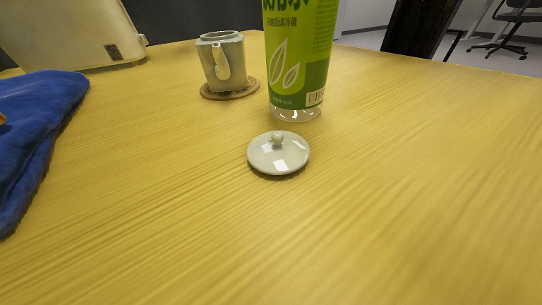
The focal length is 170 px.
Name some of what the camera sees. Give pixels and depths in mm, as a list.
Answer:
- water bottle [286,32]: 129 mm
- brown coaster [241,92]: 244 mm
- teapot lid [284,157]: 134 mm

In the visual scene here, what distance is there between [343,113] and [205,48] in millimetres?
187

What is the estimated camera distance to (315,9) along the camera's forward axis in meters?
0.119

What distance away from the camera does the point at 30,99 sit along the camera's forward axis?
0.691 feet

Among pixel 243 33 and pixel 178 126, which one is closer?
pixel 178 126

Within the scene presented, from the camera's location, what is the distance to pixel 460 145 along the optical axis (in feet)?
0.483

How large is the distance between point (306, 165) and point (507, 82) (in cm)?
32.8

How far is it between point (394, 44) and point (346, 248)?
0.707 m

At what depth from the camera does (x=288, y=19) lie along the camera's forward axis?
0.405 feet

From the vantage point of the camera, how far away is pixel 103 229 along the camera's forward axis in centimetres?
11.0

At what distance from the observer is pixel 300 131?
176 millimetres

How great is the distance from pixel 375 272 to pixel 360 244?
13mm

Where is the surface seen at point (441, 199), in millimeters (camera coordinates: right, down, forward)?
(114, 31, 111)

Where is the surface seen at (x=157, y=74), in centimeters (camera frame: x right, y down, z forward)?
(-24.2, -16.6, 35.3)

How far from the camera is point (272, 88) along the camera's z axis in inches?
6.76

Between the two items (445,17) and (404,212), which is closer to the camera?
(404,212)

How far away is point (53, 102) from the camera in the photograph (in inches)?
8.42

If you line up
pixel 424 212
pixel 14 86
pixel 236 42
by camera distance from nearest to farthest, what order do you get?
1. pixel 424 212
2. pixel 236 42
3. pixel 14 86
